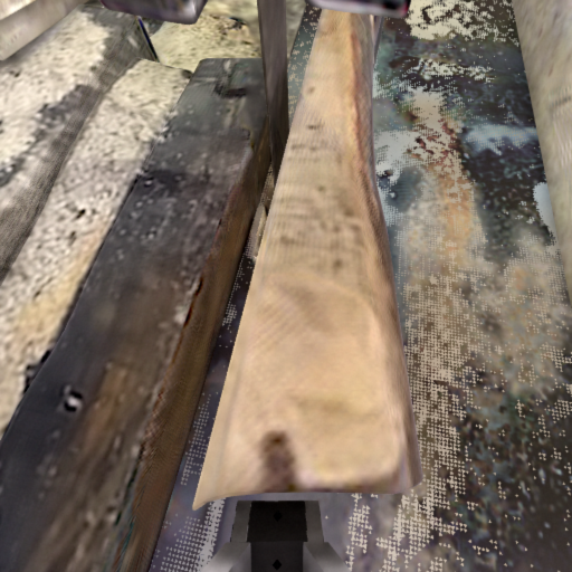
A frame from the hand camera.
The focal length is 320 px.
**Question:** is the pale wooden plank seen at column 278, row 415 closer than 0.2 metres to the camera
**Answer:** Yep

**Question:** What's the depth of the spot at pixel column 120, row 511 in this frame?
**Answer:** 0.144 metres

**Question:** Estimate how far from the lens the spot at pixel column 283, row 453 is.
**Answer:** 0.098 metres

**Question:** how about the spot at pixel column 478, row 286, is it farther than 0.4 metres from the camera
**Answer:** Nope

**Question:** Tell me the distance from the viewpoint to the spot at pixel column 339, row 402.
**Answer:** 0.103 metres

**Question:** Is the spot at pixel column 456, row 253 in front of the spot at pixel column 32, row 391, as seen from the camera?
**Answer:** Nope

**Question:** I want to know how far the spot at pixel column 502, row 38 is from the camera.
**Answer:** 0.366 metres

